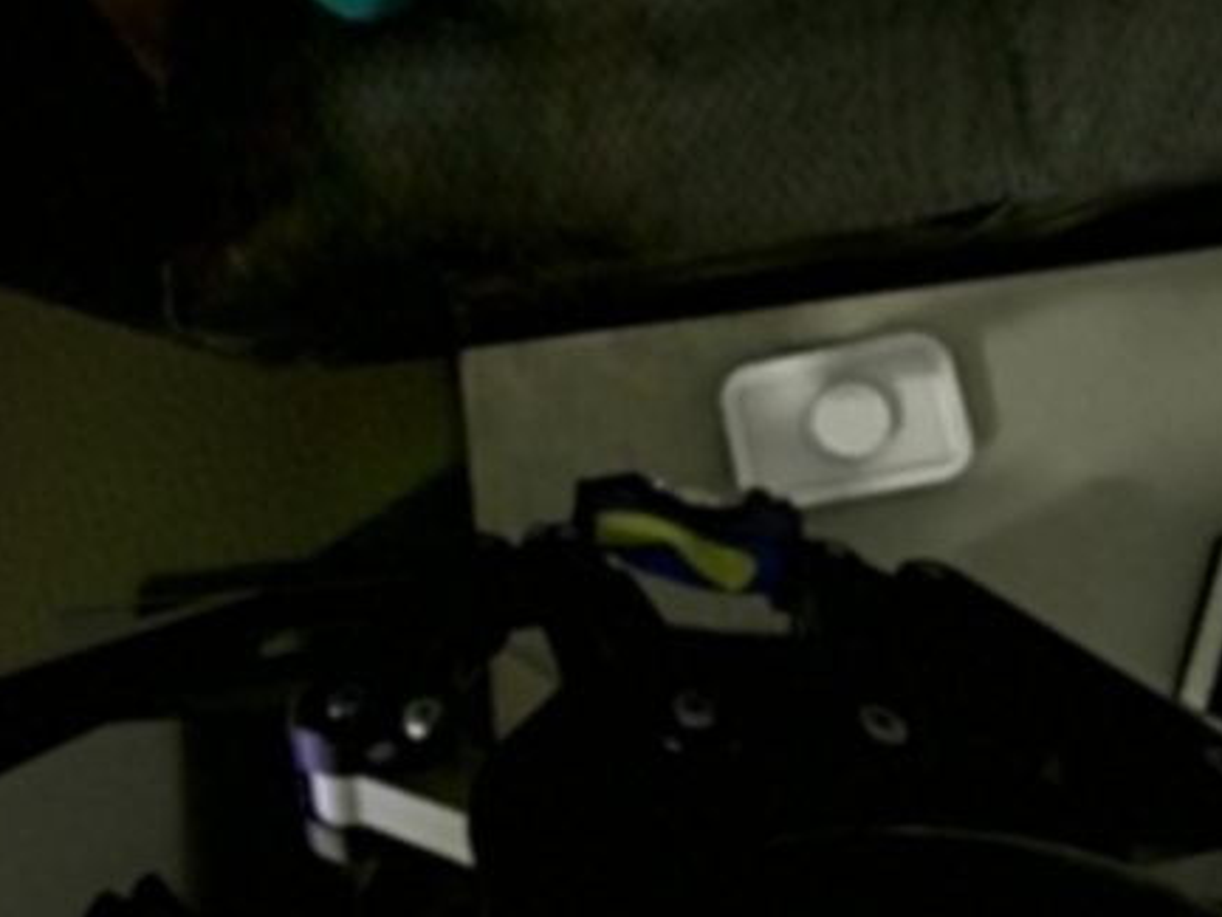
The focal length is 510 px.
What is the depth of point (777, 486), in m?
0.363
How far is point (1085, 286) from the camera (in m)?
0.384
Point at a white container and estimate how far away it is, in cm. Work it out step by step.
Position in the image: (853, 421)
Edges: (731, 446), (962, 398)
Apparent size = √((962 - 731)² + (446 - 398)²) = 236 px
Actual size ≈ 16.0 cm
Depth = focal length · actual size / apparent size = 510 · 16.0 / 236 = 34.6 cm
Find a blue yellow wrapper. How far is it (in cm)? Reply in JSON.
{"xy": [664, 529], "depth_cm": 13.6}
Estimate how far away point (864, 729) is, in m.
0.068
